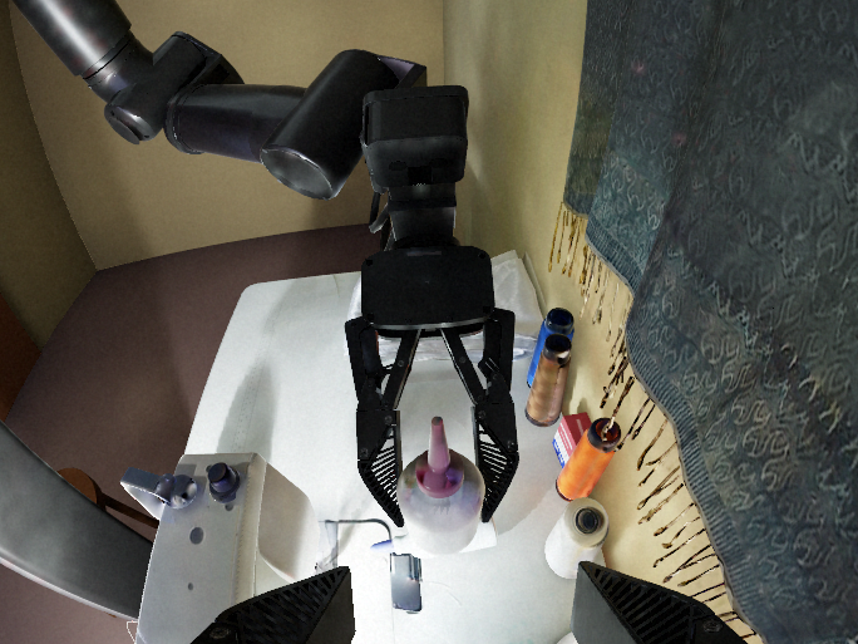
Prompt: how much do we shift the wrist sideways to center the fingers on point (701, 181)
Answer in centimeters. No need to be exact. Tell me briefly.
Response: 13 cm right, roughly.

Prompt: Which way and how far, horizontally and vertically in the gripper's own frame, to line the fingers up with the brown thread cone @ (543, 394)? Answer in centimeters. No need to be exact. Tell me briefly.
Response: It's 10 cm right and 5 cm up.

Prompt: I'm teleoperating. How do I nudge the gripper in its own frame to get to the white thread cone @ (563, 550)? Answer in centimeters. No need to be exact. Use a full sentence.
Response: Move the gripper 10 cm right, 9 cm down and 22 cm forward.

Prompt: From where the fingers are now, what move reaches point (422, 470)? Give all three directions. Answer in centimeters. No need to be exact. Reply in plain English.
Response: To get to point (422, 470): 2 cm left, 3 cm up and 7 cm forward.

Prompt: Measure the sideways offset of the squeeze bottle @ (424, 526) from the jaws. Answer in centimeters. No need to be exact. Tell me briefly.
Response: Around 2 cm left.

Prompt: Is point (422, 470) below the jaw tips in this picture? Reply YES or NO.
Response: NO.

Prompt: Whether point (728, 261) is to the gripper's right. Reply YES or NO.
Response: YES

